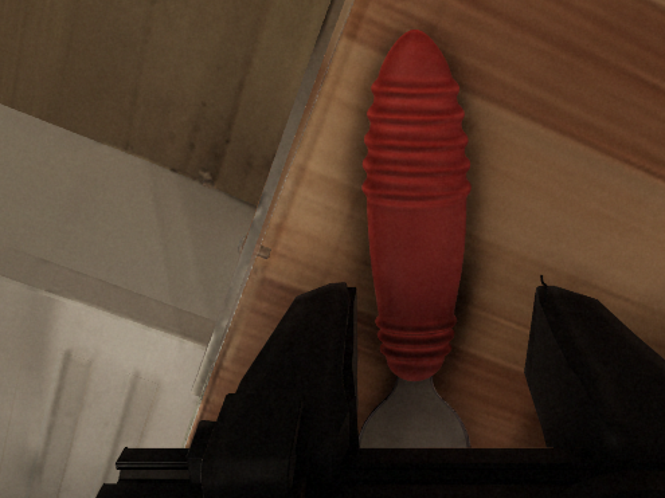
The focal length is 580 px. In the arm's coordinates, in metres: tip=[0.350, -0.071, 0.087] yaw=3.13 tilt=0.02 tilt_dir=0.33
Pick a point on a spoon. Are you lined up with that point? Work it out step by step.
Spoon: at (419, 120)
Where the gripper would land: (439, 299)
Error right in the image: about -0.005 m
Error up in the image: about 0.040 m
Image right, in the arm's axes = (cos(yaw), sin(yaw)) = (cos(3.13), sin(3.13)) = (-1.000, 0.012)
Image up, in the arm's axes = (-sin(yaw), cos(yaw)) = (-0.012, -1.000)
Move = error right * image right + error up * image up = -0.005 * (-1.000, 0.012) + 0.040 * (-0.012, -1.000) = (0.005, -0.040) m
New position = tip + move = (0.350, -0.071) + (0.005, -0.040) = (0.355, -0.111) m
Distance to move = sqrt(0.005^2 + (-0.040)^2) = 0.040 m
Lined up (within 0.02 m)? 0.040 >= 0.02, so no
